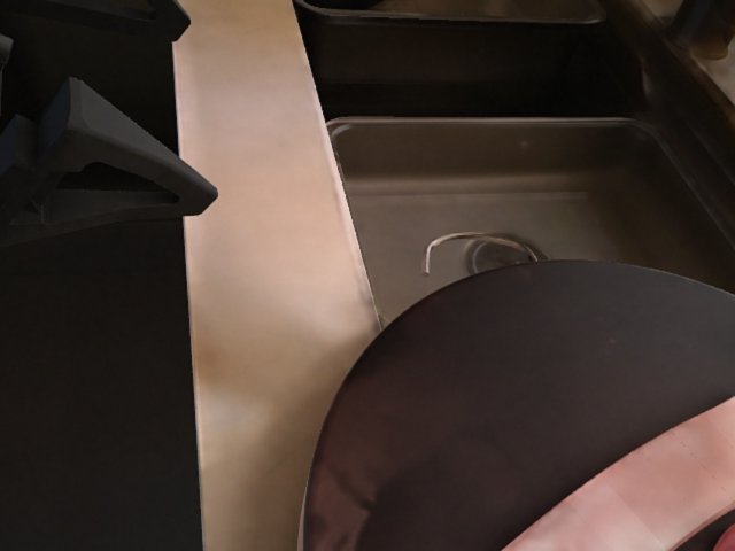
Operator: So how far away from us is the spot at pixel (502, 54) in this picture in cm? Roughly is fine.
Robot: approx. 80 cm
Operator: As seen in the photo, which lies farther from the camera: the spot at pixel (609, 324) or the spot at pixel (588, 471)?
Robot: the spot at pixel (609, 324)
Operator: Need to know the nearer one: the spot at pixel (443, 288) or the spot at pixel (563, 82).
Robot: the spot at pixel (443, 288)
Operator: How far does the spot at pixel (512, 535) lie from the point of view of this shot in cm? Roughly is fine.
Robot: approx. 30 cm
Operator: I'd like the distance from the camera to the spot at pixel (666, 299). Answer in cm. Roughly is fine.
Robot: approx. 41 cm
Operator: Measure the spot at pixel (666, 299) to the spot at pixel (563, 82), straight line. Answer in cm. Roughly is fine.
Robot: approx. 52 cm
